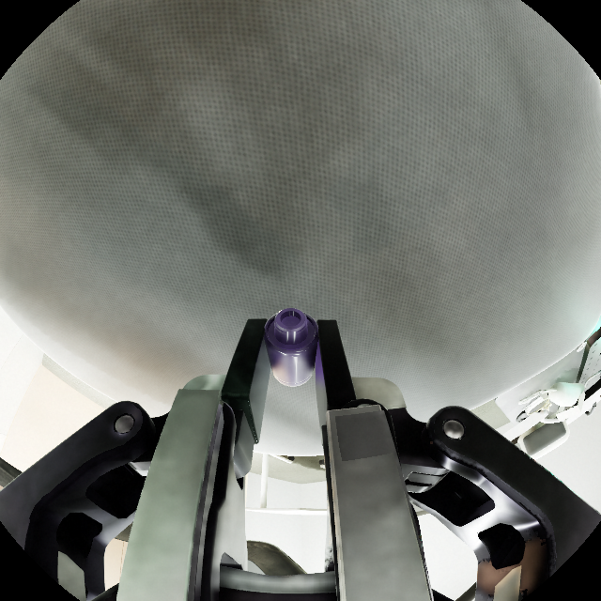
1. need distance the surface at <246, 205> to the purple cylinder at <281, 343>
They're about 4.8 cm apart.
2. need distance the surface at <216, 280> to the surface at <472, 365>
They're about 16.9 cm apart.
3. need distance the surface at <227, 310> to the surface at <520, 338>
They're about 18.7 cm apart.
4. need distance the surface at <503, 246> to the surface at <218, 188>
They're about 12.3 cm apart.
